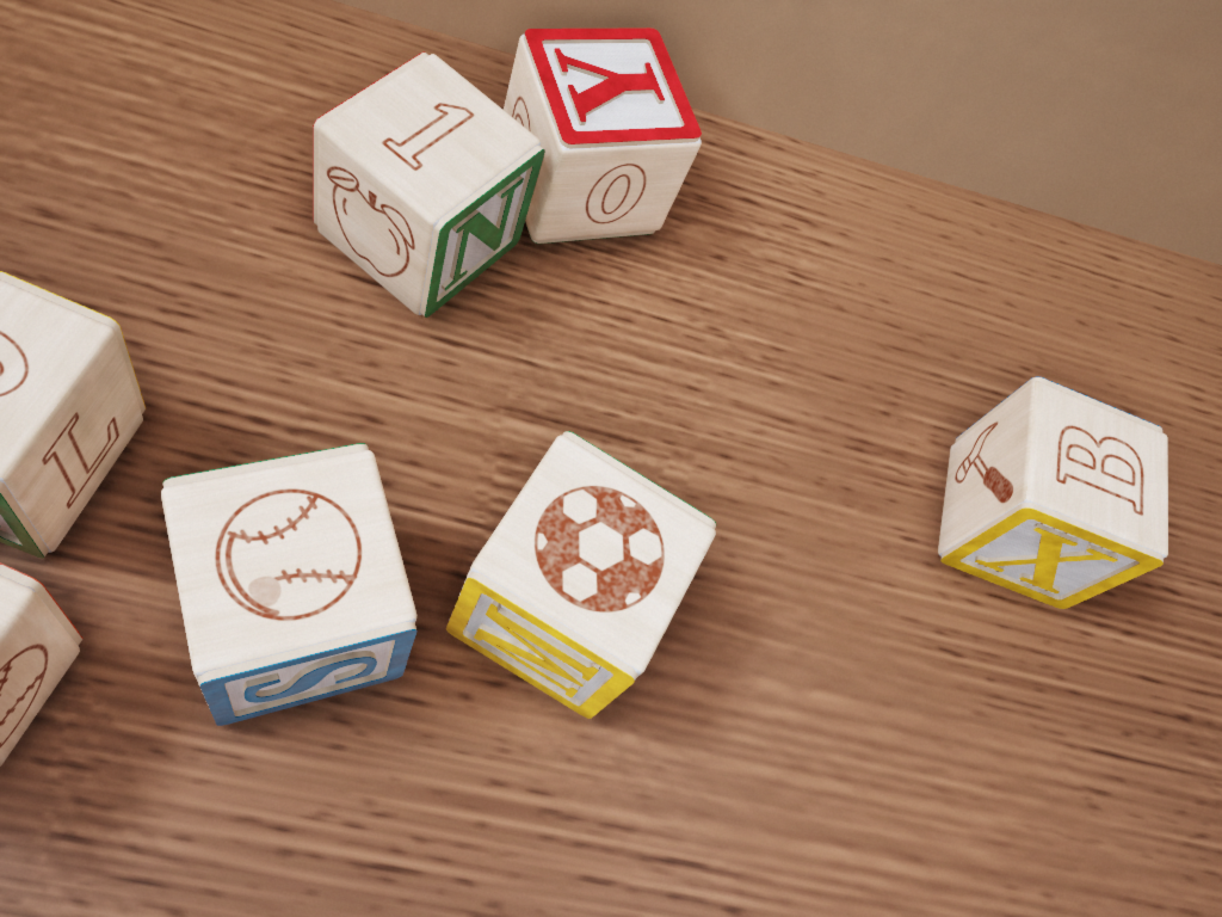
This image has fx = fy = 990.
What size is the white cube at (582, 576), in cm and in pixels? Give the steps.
True size ≈ 4.0 cm
Edge pixels: (520, 677), (645, 476)
Size in pixels = √((645 - 520)² + (677 - 476)²) = 237 px
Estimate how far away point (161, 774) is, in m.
0.148
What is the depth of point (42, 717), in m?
0.148
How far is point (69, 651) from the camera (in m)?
0.148
